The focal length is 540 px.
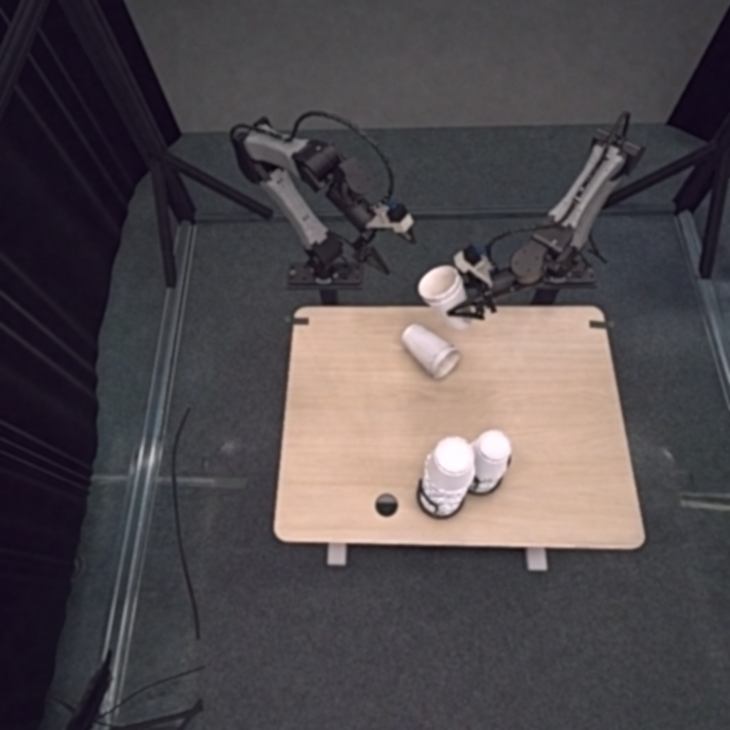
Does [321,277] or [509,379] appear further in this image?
[321,277]

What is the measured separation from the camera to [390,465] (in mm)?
1251

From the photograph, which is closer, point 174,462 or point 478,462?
point 478,462

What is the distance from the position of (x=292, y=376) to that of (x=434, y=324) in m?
0.390

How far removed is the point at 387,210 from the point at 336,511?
0.656m

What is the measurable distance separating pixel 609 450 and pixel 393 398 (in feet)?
1.669

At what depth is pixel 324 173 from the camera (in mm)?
1069

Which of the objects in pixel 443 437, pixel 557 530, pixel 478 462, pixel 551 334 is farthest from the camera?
pixel 551 334

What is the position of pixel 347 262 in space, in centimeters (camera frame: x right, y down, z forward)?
(-4.7, -27.2, 144.4)

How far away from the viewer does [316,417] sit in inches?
51.57

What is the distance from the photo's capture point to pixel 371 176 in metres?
1.019

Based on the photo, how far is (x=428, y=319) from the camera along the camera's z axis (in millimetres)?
1411

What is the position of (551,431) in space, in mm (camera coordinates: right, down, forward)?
(437, 154, 1267)

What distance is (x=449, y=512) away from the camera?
1.182 m

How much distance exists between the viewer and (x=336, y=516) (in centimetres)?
120.7

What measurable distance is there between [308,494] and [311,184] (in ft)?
2.203

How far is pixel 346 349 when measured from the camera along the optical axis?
138.6 cm

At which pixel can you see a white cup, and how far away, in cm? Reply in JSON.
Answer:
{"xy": [424, 347], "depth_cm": 129.6}
